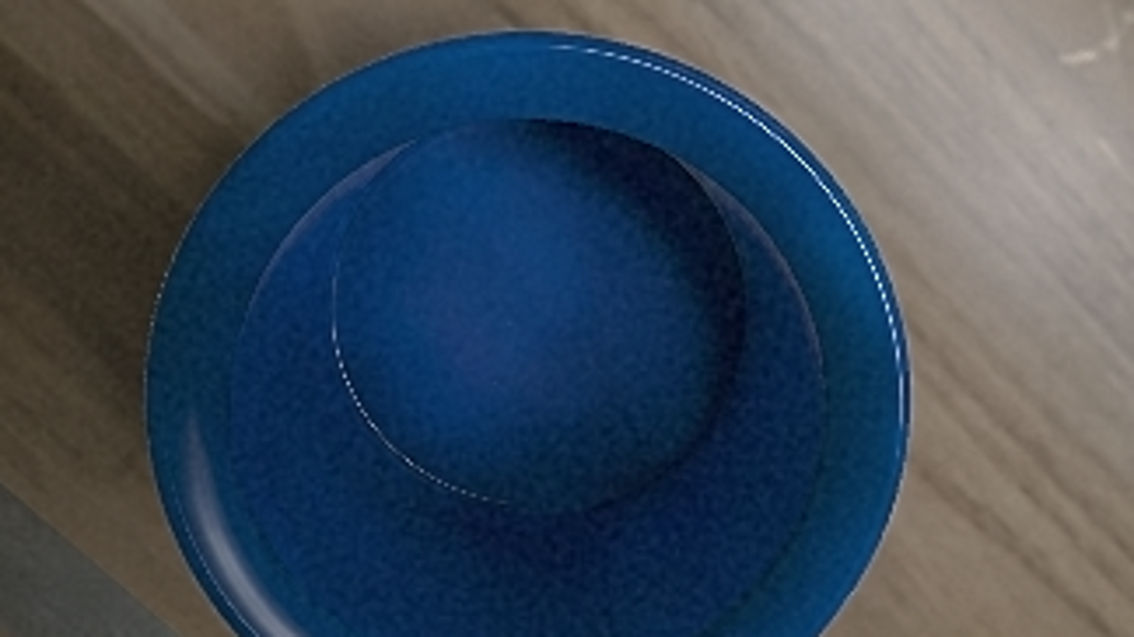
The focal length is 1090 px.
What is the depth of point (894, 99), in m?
0.156
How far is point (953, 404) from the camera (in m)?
0.165
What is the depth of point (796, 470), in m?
0.127
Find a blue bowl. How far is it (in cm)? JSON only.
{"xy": [386, 470], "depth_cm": 15.9}
